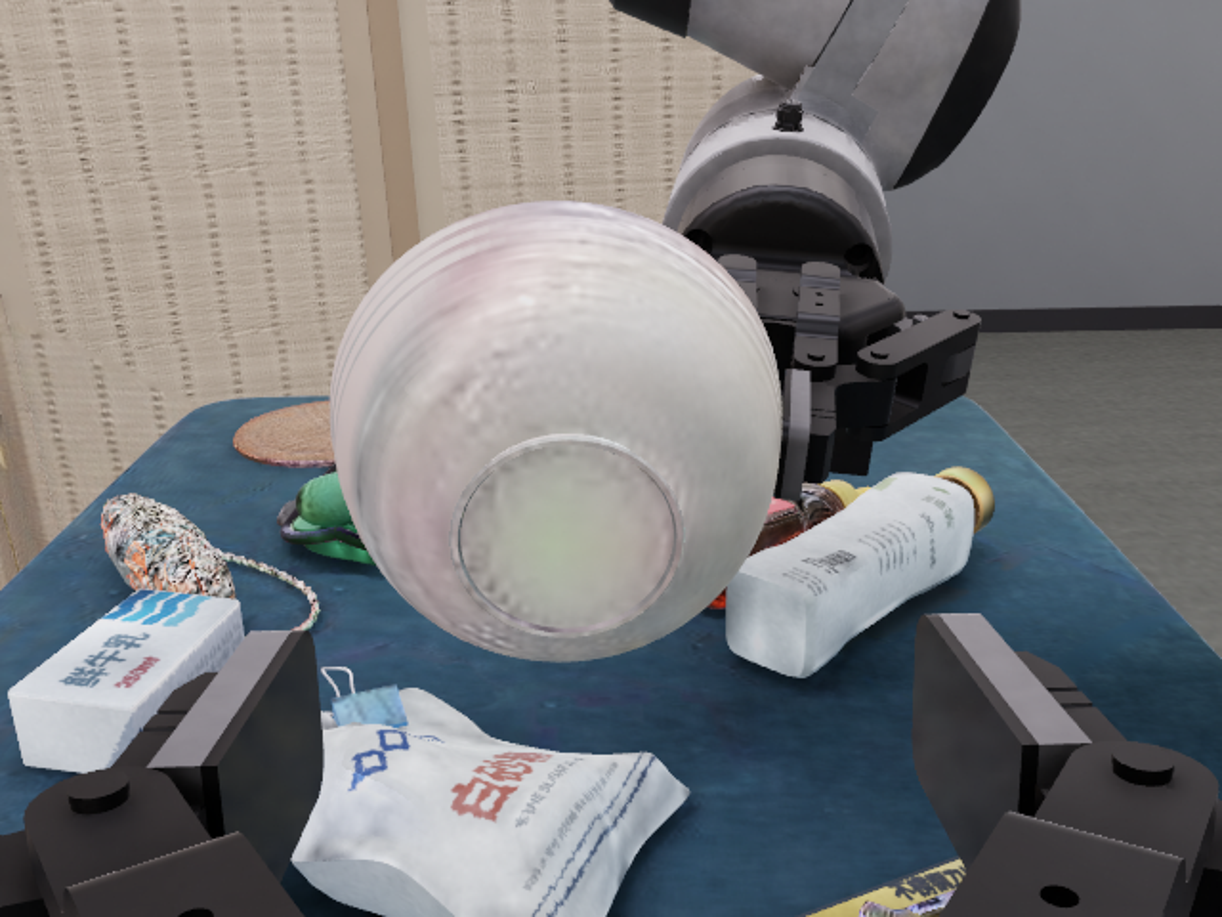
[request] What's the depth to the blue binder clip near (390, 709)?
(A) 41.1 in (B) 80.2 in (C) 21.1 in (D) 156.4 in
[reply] (C)
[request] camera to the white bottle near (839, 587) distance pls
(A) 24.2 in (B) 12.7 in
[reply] (A)
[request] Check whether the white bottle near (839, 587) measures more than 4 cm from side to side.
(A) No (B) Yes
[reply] (B)
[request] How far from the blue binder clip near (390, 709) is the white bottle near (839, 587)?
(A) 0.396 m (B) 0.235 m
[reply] (B)
